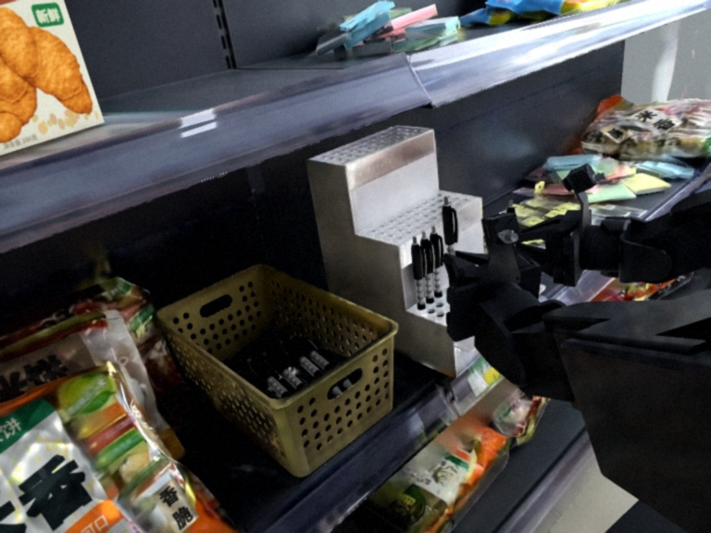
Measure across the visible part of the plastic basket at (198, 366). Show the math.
True span ≈ 19.4 cm
Edges: (225, 416), (331, 293)
Apparent span = √((331 − 225)² + (416 − 293)²) = 162 px
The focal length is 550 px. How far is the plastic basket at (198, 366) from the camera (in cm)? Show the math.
Depth = focal length × true span ÷ apparent span = 550 × 19.4 ÷ 162 = 65.9 cm
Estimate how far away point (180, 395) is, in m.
0.665
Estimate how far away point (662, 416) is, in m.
0.221
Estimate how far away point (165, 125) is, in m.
0.377
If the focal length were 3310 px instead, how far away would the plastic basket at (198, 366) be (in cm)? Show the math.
Depth = focal length × true span ÷ apparent span = 3310 × 19.4 ÷ 162 = 396.4 cm
